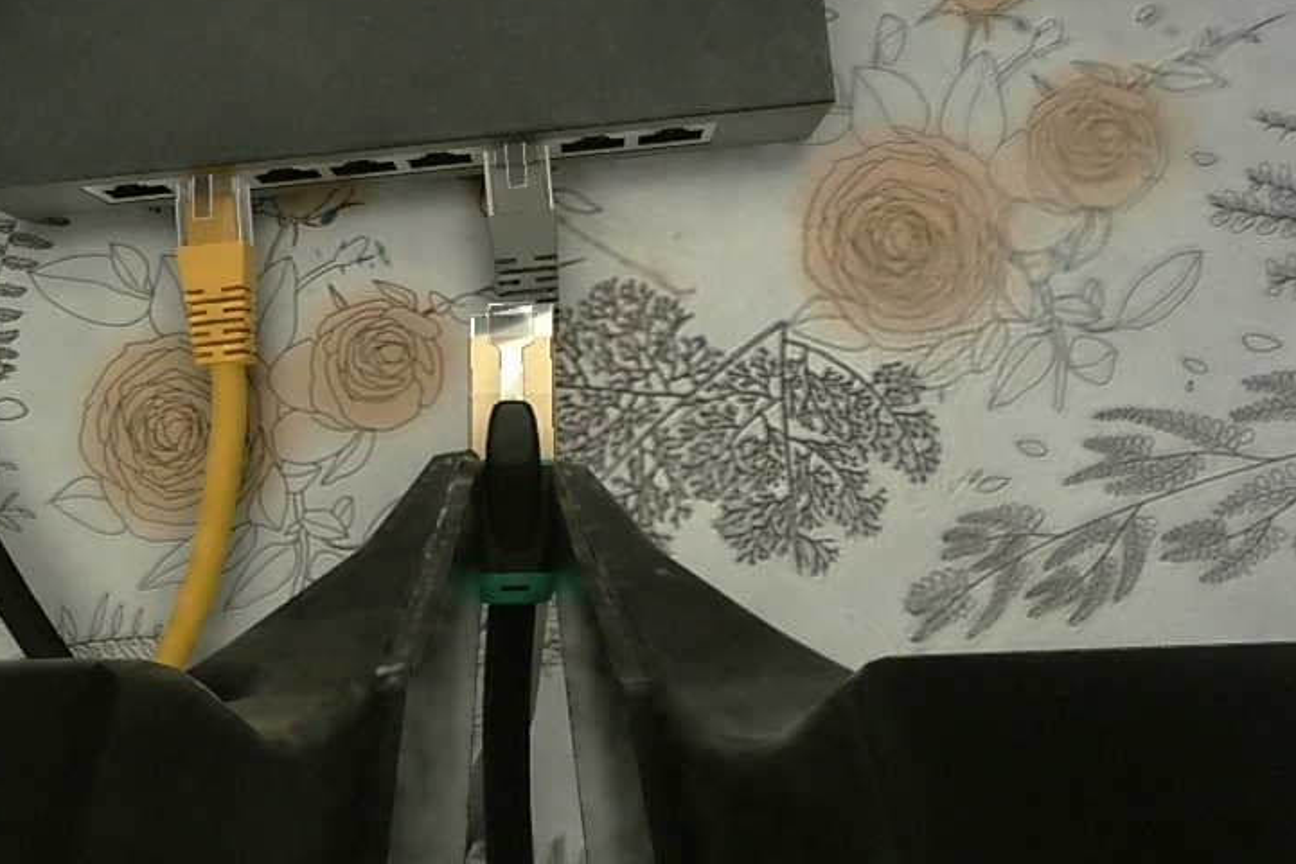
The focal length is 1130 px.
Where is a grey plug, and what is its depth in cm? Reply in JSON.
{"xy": [509, 191], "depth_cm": 20.7}
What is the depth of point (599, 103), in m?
0.200
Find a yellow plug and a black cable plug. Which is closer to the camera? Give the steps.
Yellow plug: pixel (213, 248), depth ≈ 20.8 cm
Black cable plug: pixel (511, 444), depth ≈ 14.4 cm
Comparison: 14.4 < 20.8
Closer to the camera: black cable plug
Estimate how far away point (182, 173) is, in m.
0.205
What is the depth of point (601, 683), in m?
0.094
